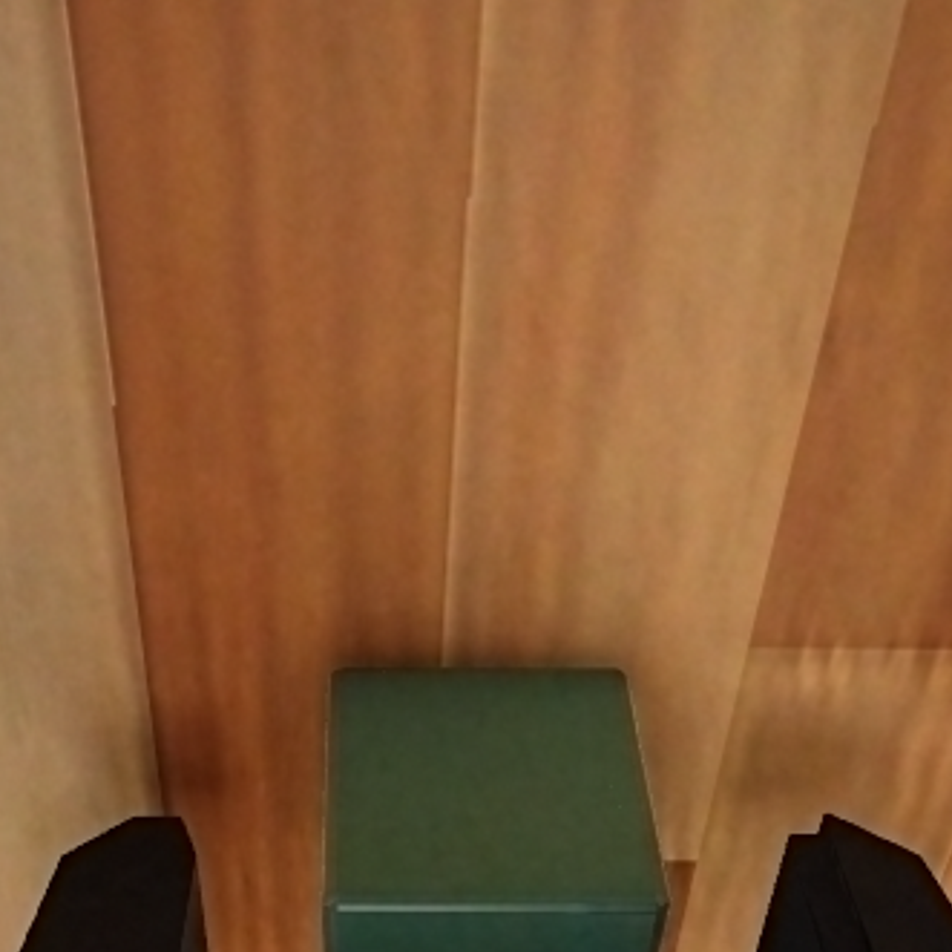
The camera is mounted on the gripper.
[INFO] pixel <366, 87> distance (gripper tips) (inches): 3
[INFO] pixel <27, 234> left-right relation to gripper: left
[INFO] distance from fingertips to pixel <401, 680> (inches): 1
